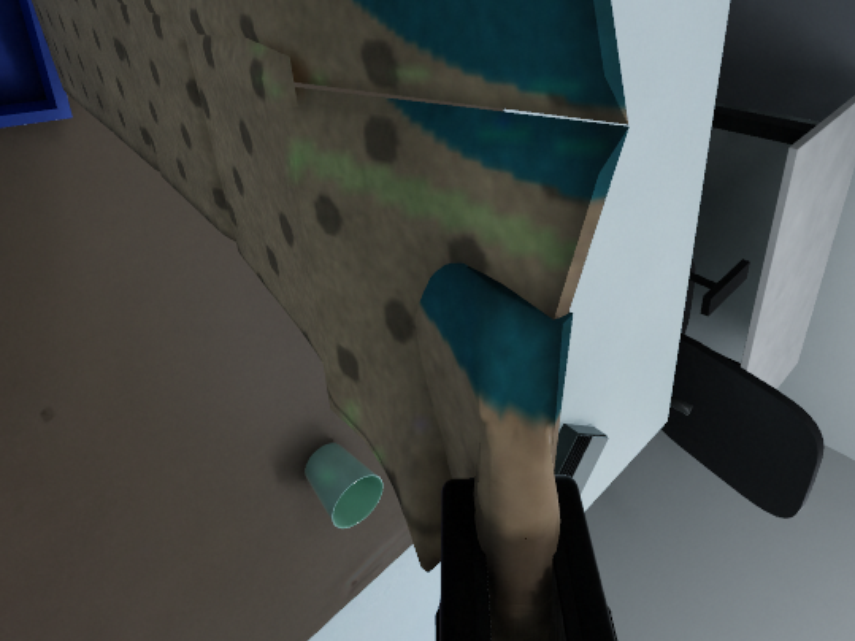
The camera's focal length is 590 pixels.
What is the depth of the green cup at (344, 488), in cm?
77.0
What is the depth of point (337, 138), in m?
0.11
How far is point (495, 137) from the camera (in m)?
0.09
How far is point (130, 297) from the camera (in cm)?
54.3
